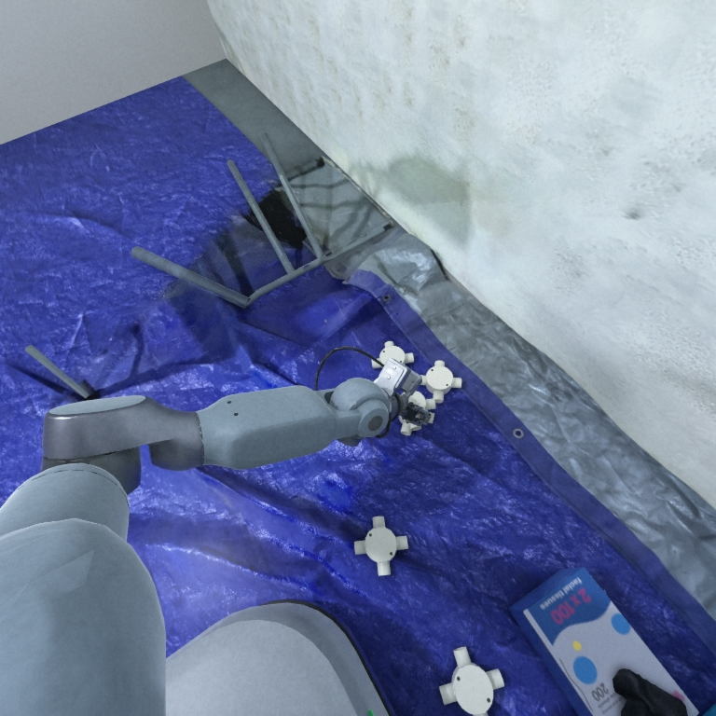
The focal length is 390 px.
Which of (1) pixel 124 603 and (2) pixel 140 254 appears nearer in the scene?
(1) pixel 124 603

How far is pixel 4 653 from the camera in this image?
12.6cm

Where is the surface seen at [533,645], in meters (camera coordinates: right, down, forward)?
(0.316, 0.517, 0.698)

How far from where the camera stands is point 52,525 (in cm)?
19.7

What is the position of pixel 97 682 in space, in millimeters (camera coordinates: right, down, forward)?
(-89, 112, 133)

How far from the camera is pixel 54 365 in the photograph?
115.1cm

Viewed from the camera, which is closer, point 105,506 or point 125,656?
point 125,656

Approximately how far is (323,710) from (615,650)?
0.462m

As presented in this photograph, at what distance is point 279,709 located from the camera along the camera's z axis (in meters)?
0.500

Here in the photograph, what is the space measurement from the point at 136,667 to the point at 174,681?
521mm

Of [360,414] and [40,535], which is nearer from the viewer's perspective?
[40,535]

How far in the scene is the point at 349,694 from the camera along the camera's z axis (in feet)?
1.704

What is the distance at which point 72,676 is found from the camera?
129 millimetres

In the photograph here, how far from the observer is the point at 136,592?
0.602ft

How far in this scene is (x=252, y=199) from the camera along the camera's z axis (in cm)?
142.3

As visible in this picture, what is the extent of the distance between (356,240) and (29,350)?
1.066 meters

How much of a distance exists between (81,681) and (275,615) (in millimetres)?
531
